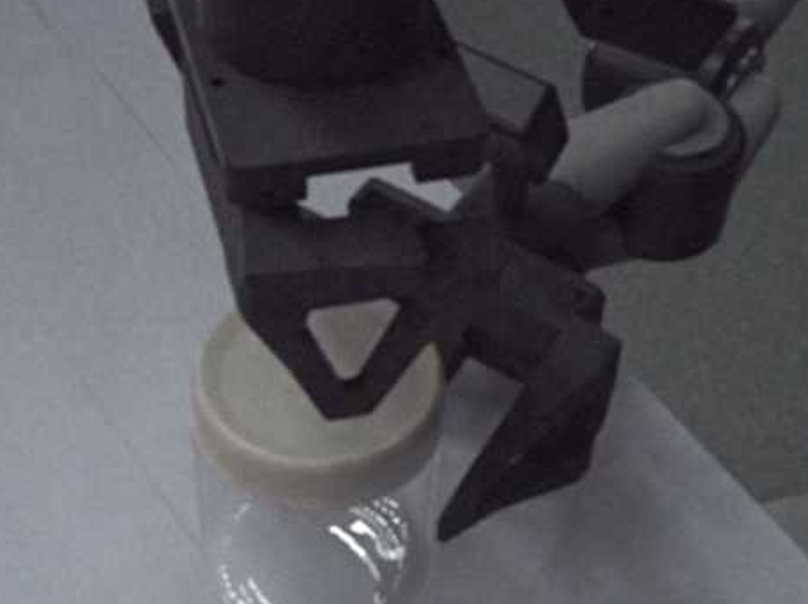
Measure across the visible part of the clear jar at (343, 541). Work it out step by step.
Real size ~ 7.9 cm
Endpoints: (201, 540), (431, 543)
Size in the image = sqrt((431 - 201)**2 + (543 - 540)**2) = 230 px
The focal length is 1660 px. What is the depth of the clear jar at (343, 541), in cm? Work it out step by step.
Depth = focal length * real size / size in the image = 1660 * 7.9 / 230 = 57.0 cm
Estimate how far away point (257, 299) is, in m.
0.393
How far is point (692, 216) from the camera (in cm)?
64.8
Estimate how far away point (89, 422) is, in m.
0.648
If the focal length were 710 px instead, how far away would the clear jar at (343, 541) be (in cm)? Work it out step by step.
Depth = focal length * real size / size in the image = 710 * 7.9 / 230 = 24.4 cm
